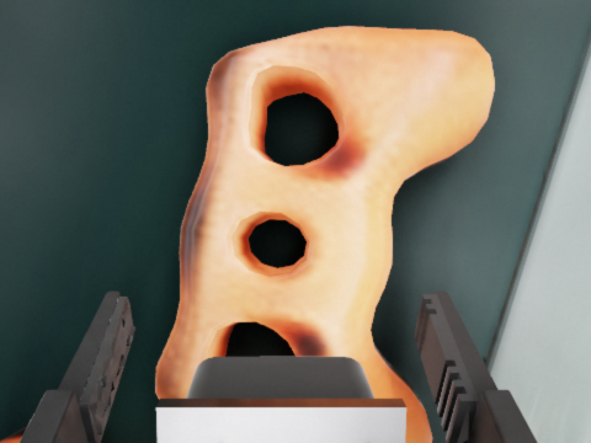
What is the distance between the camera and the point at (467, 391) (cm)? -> It's 12.1 cm away.
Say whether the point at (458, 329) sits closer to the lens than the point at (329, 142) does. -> yes
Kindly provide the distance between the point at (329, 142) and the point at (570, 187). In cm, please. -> Best guess: 8.0 cm.
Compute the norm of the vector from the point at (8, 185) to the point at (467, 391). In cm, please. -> Roughly 17.5 cm in a straight line.
